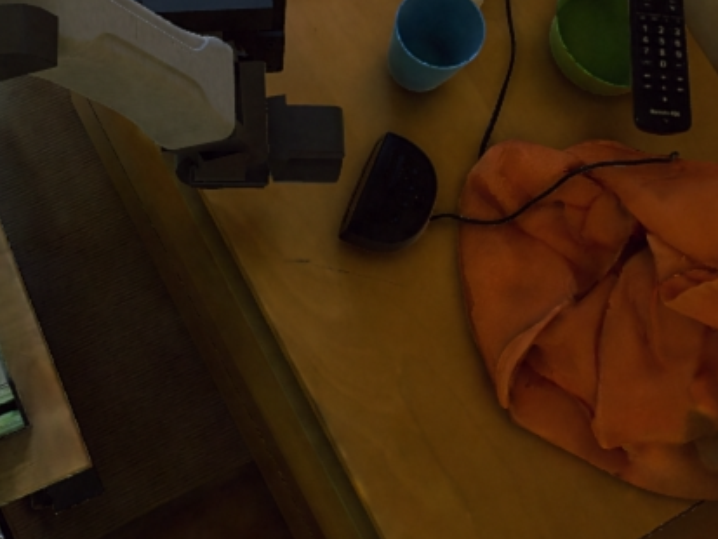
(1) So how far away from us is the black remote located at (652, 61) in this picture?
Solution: 0.960 m from the camera.
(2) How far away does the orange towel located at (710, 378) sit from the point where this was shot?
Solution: About 0.899 m from the camera.
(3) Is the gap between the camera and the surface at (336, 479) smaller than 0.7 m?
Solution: no
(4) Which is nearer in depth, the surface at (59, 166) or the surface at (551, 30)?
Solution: The surface at (551, 30) is the nearer one.
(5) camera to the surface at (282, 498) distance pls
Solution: It's 1.502 m away.
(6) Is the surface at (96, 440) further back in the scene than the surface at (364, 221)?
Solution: yes
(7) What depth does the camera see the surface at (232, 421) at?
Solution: Roughly 1.659 m from the viewpoint.
